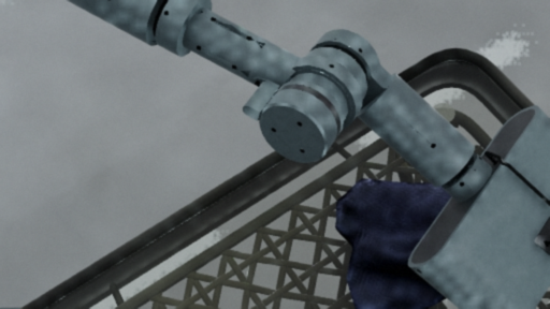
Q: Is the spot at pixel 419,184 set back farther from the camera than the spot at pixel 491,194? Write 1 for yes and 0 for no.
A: 1
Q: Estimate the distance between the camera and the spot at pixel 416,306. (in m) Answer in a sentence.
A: It's about 0.718 metres away.
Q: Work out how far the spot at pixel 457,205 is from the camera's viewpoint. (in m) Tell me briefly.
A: About 0.570 metres from the camera.
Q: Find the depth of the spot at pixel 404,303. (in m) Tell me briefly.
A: Depth: 0.723 metres.
